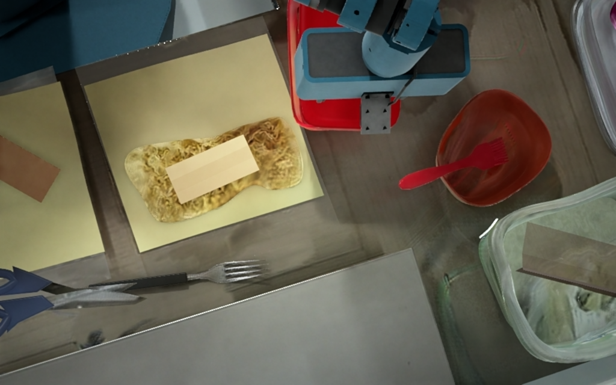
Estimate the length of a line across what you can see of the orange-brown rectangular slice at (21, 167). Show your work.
Actual size ~ 4.6 cm
Endpoints: (11, 186), (30, 152)
Apparent size = sqrt((30 - 11)**2 + (186 - 152)**2) = 39 px
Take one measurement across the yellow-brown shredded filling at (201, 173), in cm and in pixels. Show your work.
Actual size ~ 20.2 cm
Endpoints: (136, 189), (300, 151)
Apparent size = sqrt((300 - 136)**2 + (189 - 151)**2) = 168 px
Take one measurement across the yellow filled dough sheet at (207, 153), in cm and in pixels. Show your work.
Actual size ~ 21.1 cm
Endpoints: (177, 58), (230, 224)
Apparent size = sqrt((230 - 177)**2 + (224 - 58)**2) = 174 px
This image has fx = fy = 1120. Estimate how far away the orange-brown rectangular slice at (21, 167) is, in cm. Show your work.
Depth = focal length * actual size / apparent size = 1120 * 4.6 / 39 = 132.1 cm
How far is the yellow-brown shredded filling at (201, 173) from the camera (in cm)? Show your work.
Depth = focal length * actual size / apparent size = 1120 * 20.2 / 168 = 134.7 cm
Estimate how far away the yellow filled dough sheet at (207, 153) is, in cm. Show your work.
Depth = focal length * actual size / apparent size = 1120 * 21.1 / 174 = 135.8 cm
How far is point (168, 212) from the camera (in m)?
1.339
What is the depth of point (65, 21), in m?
1.957
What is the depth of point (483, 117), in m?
1.383
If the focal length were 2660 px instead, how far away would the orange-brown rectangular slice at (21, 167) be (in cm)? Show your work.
Depth = focal length * actual size / apparent size = 2660 * 4.6 / 39 = 313.7 cm
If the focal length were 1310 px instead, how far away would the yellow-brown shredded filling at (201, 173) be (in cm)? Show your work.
Depth = focal length * actual size / apparent size = 1310 * 20.2 / 168 = 157.5 cm
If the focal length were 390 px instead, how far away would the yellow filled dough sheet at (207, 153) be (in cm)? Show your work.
Depth = focal length * actual size / apparent size = 390 * 21.1 / 174 = 47.3 cm
